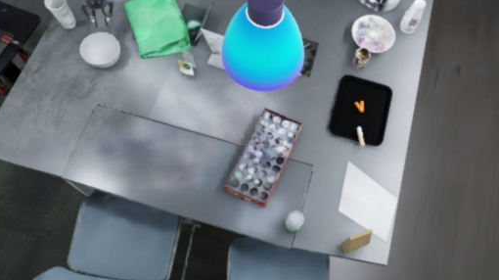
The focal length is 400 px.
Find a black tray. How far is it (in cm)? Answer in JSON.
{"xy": [361, 115], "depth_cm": 188.6}
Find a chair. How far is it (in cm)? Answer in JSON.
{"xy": [131, 247], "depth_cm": 196.2}
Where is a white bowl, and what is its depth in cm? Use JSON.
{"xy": [97, 44], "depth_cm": 186.9}
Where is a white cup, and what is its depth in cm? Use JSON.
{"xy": [65, 19], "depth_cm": 183.4}
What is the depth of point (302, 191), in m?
1.75
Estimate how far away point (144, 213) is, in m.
2.01
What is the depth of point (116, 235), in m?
1.97
